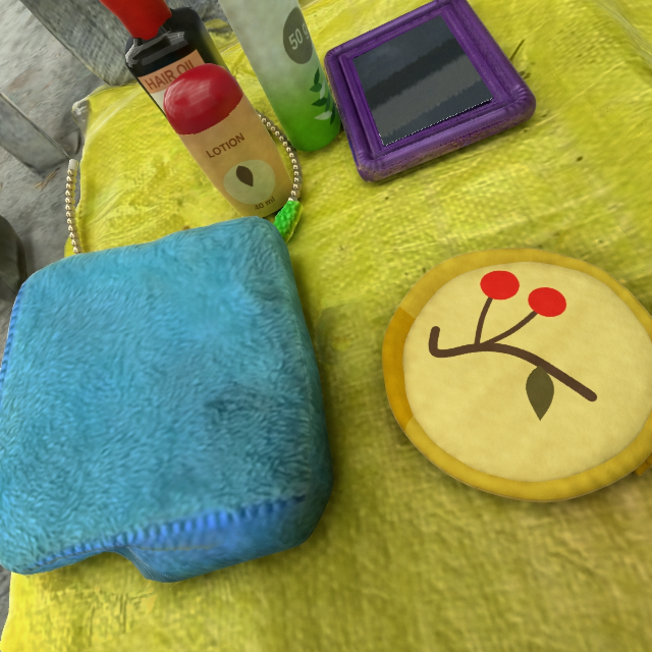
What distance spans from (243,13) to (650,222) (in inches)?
7.48

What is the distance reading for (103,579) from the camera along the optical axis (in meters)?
0.17

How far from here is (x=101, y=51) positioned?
1.089ft

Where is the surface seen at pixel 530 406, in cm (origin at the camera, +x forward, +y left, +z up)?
(14.2, -6.7, -2.7)

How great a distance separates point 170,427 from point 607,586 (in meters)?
0.15

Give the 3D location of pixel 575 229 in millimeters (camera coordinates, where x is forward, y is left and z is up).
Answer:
(183, -105, 41)

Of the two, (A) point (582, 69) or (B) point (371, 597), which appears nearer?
(B) point (371, 597)

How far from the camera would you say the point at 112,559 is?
0.18 meters

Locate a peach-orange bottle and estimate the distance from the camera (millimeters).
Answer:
(253, 176), 219 millimeters

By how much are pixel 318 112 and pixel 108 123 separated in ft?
0.57

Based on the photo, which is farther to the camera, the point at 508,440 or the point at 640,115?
the point at 640,115

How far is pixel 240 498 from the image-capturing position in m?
0.15

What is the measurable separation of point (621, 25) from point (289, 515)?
0.888 ft

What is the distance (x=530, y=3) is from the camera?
0.24 meters

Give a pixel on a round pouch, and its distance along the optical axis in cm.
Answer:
(503, 403), 14.5 cm

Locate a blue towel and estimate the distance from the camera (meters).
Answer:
[204,467], 0.158 meters

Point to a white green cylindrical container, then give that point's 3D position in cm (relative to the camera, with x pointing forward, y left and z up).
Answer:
(288, 62), at (21.1, 1.8, 12.8)

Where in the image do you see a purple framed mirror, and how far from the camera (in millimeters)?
[445, 90], 232 millimeters

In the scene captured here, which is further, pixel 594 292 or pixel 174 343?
pixel 174 343

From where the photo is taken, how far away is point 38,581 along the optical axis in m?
0.18

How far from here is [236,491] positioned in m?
0.15

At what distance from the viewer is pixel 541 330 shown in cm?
15.2
